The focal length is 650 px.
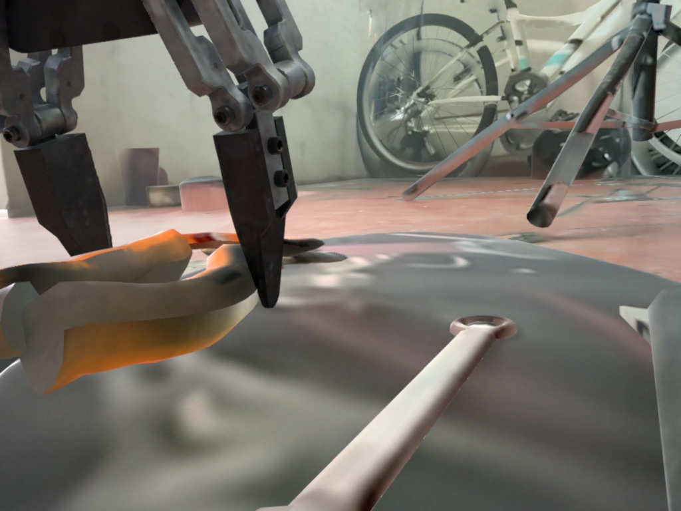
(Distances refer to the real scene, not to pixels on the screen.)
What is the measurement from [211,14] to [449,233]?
41.0 cm

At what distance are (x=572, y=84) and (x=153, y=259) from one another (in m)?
1.149

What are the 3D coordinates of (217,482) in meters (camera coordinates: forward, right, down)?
(0.150, -0.029, 0.053)

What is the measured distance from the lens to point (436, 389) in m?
0.176

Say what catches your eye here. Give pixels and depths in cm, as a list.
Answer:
- beige-grey tub (167, 192): 163.8 cm
- orange handled pliers (132, 310): 15.6 cm
- dull purple-grey container (137, 173): 168.1 cm
- silver ring spanner (349, 487): 12.0 cm
- dark tripod repair stand (584, 131): 86.4 cm

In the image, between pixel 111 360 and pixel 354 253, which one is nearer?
pixel 111 360

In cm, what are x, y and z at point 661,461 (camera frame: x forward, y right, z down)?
(15.0, 7.5, 4.8)

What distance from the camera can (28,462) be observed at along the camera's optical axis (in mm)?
169

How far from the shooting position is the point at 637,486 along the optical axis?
141 mm

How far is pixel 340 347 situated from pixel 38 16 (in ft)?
0.479

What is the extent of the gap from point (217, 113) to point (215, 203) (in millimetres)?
1319

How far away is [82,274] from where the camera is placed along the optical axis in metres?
0.199

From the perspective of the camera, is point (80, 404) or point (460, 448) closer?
point (460, 448)

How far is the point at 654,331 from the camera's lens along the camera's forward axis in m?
0.185

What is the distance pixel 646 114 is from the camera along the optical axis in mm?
1187

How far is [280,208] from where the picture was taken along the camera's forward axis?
0.661 feet

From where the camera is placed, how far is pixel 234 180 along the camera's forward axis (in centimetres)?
18.5
